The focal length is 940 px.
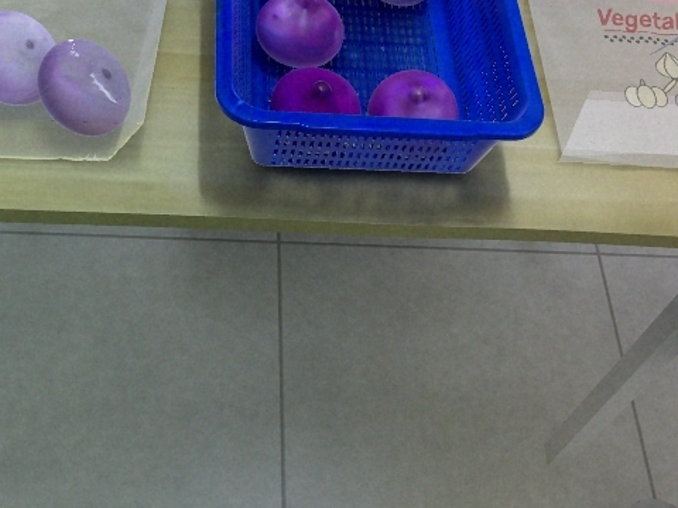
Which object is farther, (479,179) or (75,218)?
(479,179)

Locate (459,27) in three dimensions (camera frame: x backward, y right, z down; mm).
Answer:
(-911, 117, -219)

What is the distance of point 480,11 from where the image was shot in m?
0.87

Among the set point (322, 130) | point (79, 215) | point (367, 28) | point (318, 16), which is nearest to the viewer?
point (322, 130)

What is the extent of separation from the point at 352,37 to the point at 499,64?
17.1cm

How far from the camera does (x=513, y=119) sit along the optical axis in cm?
78.7

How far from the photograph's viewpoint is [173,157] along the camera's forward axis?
820 millimetres

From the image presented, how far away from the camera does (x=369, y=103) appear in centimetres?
83.7

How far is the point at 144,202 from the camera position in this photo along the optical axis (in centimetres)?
79.1

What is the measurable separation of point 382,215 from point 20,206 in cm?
30.0

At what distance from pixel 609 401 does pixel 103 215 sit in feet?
2.65

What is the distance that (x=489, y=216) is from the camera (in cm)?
83.5

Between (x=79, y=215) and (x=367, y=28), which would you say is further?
(x=367, y=28)

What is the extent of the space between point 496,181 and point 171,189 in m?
0.29

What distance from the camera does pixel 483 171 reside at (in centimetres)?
86.2

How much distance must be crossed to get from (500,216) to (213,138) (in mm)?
263

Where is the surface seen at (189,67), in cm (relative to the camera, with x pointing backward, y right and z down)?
(-87.8, -13.8, -17.4)

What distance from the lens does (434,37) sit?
933 millimetres

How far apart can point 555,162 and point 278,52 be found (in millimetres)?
276

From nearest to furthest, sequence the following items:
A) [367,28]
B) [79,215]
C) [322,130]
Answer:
[322,130], [79,215], [367,28]

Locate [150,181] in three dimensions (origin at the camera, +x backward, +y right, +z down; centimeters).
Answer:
(-80.3, -16.0, -6.2)

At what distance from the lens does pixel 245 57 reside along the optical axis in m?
0.83

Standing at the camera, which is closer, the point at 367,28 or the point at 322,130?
the point at 322,130
